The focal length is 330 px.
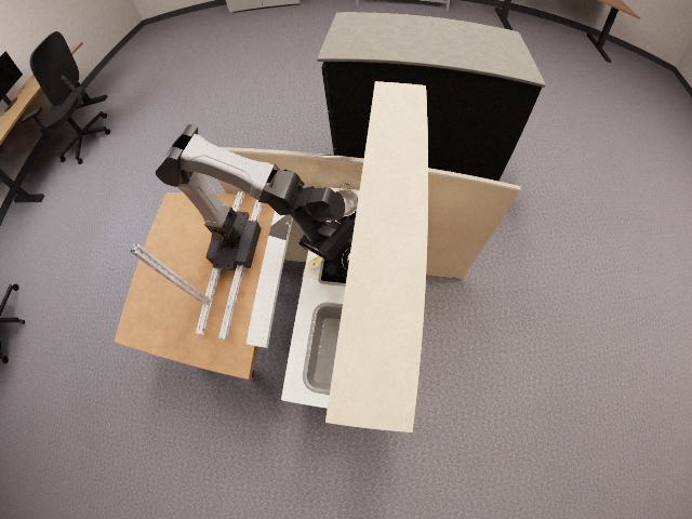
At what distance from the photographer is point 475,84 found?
91.9 cm

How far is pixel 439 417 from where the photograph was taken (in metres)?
1.279

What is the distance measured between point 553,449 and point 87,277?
2823 millimetres

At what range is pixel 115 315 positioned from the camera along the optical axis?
5.146 feet

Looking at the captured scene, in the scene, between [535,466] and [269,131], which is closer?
[535,466]

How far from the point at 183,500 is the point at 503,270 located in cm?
196.3

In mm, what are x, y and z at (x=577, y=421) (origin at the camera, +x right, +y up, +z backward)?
(1125, -784, -1184)

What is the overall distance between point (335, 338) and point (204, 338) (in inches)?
15.41

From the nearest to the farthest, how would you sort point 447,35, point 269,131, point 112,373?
point 447,35 < point 112,373 < point 269,131

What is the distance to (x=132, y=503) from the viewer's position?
3.685 ft

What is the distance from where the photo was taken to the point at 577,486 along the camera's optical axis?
1043 mm

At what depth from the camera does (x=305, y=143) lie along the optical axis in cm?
196.8

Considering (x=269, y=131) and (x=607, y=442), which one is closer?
(x=607, y=442)

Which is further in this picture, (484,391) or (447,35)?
(484,391)

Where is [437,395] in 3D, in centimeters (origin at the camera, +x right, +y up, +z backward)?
(40.0, -59.4, -132.2)

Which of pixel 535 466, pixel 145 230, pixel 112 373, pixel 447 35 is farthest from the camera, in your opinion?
pixel 145 230

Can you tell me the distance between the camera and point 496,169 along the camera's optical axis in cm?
126.8

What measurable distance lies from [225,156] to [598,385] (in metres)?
1.849

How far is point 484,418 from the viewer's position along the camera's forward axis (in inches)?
49.40

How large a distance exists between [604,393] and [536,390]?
43.7 cm

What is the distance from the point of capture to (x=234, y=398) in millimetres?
1366

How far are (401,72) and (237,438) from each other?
5.263ft

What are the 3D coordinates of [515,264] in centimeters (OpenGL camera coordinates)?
(87.2, -2.5, -154.6)
